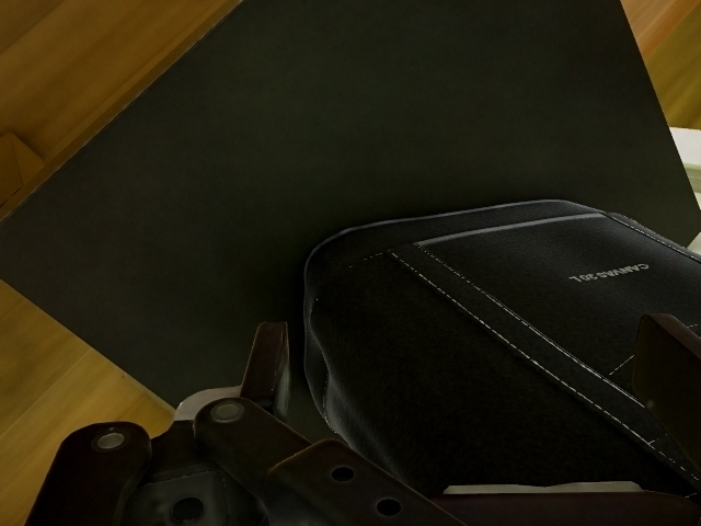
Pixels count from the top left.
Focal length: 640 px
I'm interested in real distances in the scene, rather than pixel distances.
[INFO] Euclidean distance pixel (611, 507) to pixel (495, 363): 28 centimetres.
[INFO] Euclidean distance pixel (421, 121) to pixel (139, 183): 24 centimetres.
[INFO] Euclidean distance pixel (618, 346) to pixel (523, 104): 28 centimetres.
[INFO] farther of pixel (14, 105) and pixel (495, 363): Pixel (14, 105).
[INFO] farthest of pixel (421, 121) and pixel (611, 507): Pixel (421, 121).
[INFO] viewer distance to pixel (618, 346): 39 centimetres.
